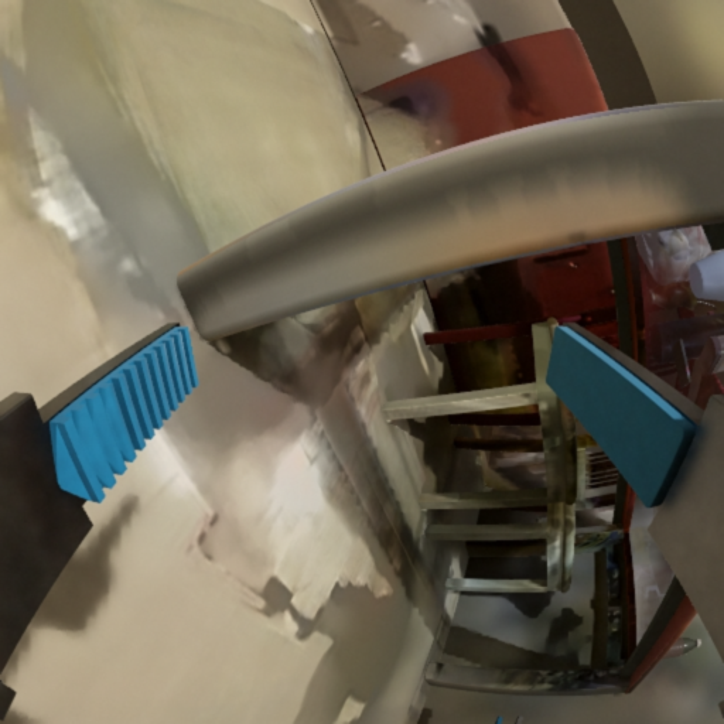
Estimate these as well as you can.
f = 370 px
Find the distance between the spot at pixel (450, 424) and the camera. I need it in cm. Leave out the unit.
156.0

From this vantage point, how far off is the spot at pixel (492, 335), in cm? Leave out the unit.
123.8

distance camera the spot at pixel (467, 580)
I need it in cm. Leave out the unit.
125.9

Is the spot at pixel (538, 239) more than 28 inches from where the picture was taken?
nope

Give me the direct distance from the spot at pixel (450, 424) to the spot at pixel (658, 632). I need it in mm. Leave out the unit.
1170

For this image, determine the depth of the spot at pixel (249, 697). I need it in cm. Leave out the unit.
43.1

